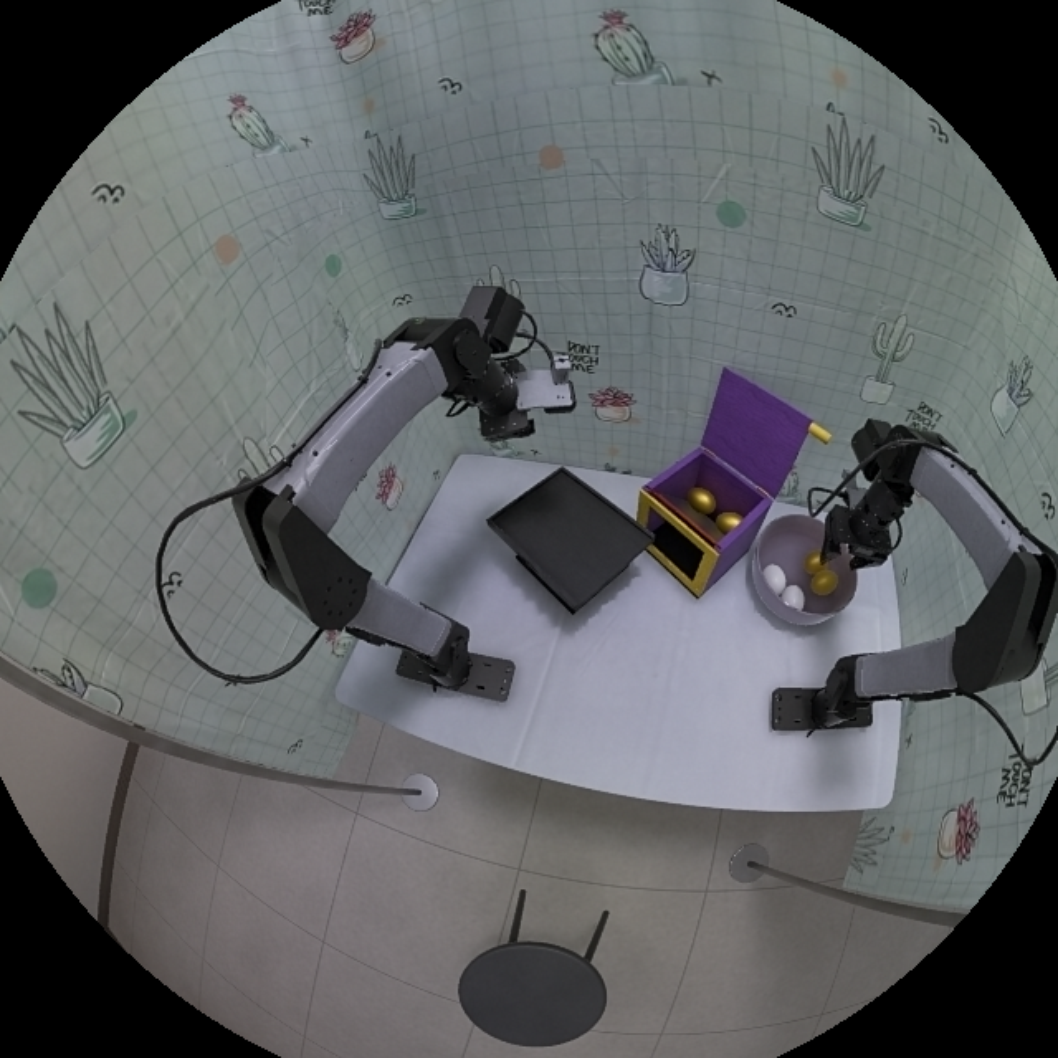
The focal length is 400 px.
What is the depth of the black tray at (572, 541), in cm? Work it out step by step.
True span ≈ 18.1 cm
Edge pixels: (528, 570), (604, 497)
Span in the image = √((604 - 528)² + (570 - 497)²) = 105 px
Distance from the camera = focal length · true span / span in the image = 400 · 18.1 / 105 = 69.0 cm
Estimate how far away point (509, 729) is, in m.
0.570
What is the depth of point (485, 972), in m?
0.469
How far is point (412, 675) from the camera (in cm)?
62.4
